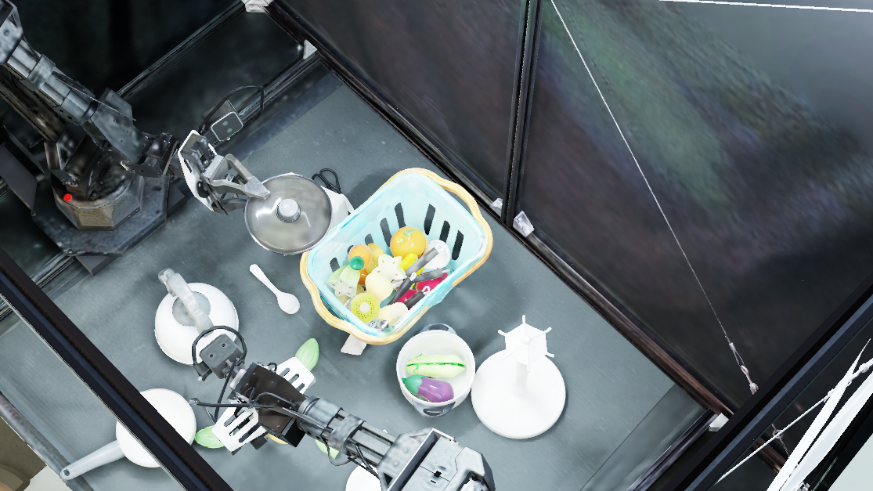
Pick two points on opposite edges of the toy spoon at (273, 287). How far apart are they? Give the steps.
True span ≈ 10.4 cm
Opposite edges: (251, 265), (297, 311)
Span in pixels = sqrt((297 - 251)^2 + (311 - 265)^2) = 65 px
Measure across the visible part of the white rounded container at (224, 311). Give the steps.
True span ≈ 11.3 cm
Opposite edges: (155, 334), (216, 287)
Span in pixels = sqrt((216 - 155)^2 + (334 - 287)^2) = 77 px
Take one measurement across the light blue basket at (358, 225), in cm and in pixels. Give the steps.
True span ≈ 29.3 cm
Opposite edges: (323, 319), (469, 193)
Span in pixels = sqrt((469 - 323)^2 + (319 - 193)^2) = 193 px
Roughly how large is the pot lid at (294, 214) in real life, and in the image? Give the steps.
True span ≈ 12.1 cm
Opposite edges: (244, 214), (332, 214)
Span in pixels = 332 - 244 = 88 px
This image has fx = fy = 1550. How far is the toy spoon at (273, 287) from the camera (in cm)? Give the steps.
Distance from the camera = focal length * true span / span in pixels = 1550 * 10.4 / 65 = 248.0 cm
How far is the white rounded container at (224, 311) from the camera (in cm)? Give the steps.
Distance from the camera = focal length * true span / span in pixels = 1550 * 11.3 / 77 = 227.5 cm
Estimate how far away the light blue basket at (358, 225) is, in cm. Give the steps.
Distance from the camera = focal length * true span / span in pixels = 1550 * 29.3 / 193 = 235.3 cm
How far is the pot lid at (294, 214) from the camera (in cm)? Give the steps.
Distance from the camera = focal length * true span / span in pixels = 1550 * 12.1 / 88 = 213.1 cm
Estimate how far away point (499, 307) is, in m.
2.389
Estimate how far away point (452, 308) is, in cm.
238.5
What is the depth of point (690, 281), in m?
2.129
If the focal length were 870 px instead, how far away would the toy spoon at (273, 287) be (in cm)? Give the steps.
Distance from the camera = focal length * true span / span in pixels = 870 * 10.4 / 65 = 139.2 cm
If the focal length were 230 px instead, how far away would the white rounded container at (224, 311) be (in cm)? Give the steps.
Distance from the camera = focal length * true span / span in pixels = 230 * 11.3 / 77 = 33.8 cm
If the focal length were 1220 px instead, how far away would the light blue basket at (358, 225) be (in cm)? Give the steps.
Distance from the camera = focal length * true span / span in pixels = 1220 * 29.3 / 193 = 185.2 cm
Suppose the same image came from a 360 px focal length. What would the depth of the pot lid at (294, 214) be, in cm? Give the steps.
Distance from the camera = focal length * true span / span in pixels = 360 * 12.1 / 88 = 49.5 cm
